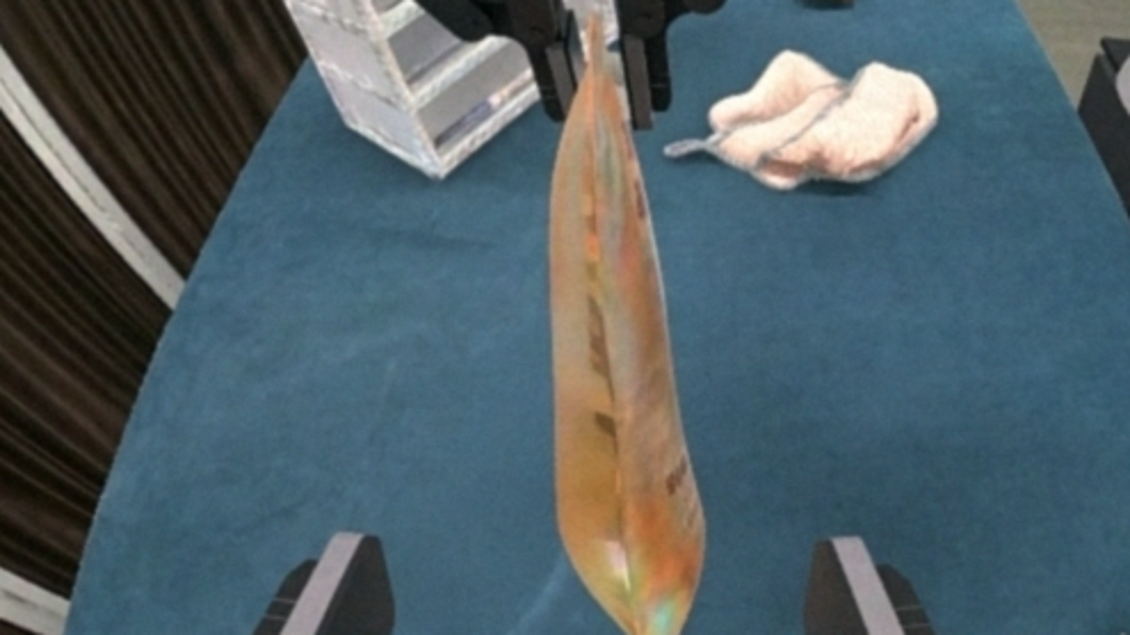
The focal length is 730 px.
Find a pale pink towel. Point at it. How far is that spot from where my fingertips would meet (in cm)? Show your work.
Where the fingertips would meet: at (596, 577), depth: about 11.8 cm
Pale pink towel: at (870, 124), depth: about 46.4 cm
Forward = object depth - fingertip depth = 46.4 - 11.8 = 34.6 cm
Right of the fingertips: about 17.0 cm
Down from the fingertips: about -15.2 cm
Total distance = sqrt(forward^2 + right^2 + down^2) = sqrt(34.6^2 + 17.0^2 + (-15.2)^2) = 41.4 cm
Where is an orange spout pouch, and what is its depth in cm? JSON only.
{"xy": [628, 531], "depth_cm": 17.0}
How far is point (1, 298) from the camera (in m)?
0.697
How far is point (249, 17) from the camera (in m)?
0.980
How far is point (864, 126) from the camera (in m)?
0.461
